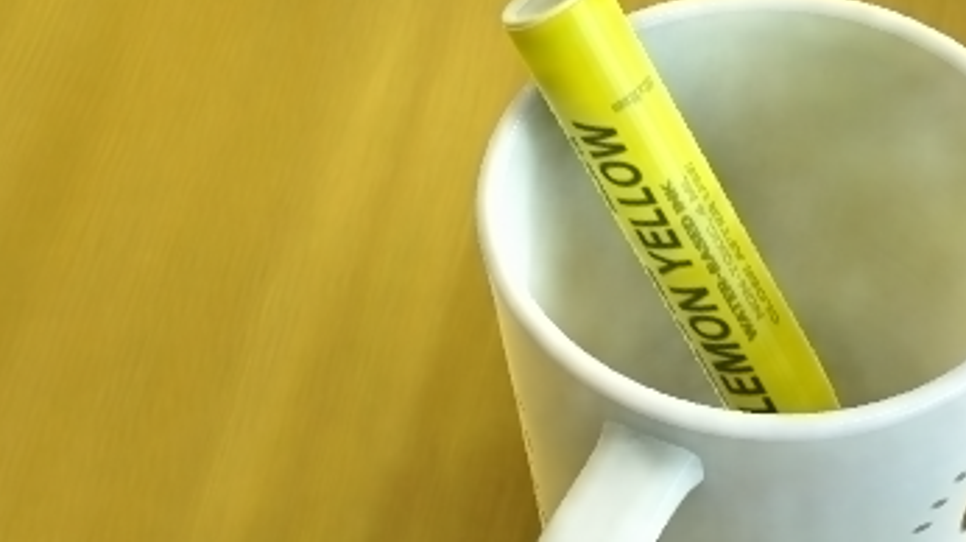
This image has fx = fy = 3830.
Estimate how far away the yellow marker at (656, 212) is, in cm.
64.4
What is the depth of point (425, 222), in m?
0.739
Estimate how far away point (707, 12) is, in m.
0.652
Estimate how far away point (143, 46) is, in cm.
77.6
